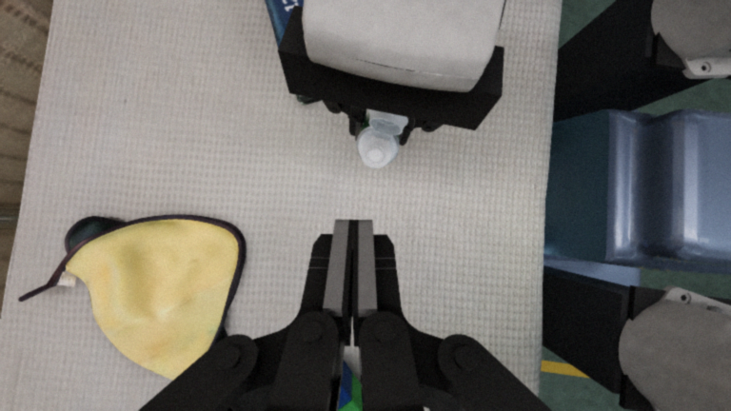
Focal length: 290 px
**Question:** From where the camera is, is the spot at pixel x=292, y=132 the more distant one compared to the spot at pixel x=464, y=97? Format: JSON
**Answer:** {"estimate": true}

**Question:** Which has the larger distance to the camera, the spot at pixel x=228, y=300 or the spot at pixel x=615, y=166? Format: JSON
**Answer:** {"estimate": "spot at pixel x=615, y=166"}

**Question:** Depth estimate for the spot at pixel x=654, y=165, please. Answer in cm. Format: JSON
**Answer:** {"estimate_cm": 44.4}

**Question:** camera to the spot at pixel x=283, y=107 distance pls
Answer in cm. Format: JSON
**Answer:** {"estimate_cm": 41.7}

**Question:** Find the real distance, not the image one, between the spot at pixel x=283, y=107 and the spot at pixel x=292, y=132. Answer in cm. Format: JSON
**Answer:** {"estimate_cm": 3.9}

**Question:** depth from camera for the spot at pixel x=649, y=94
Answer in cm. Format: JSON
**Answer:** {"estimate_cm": 54.0}

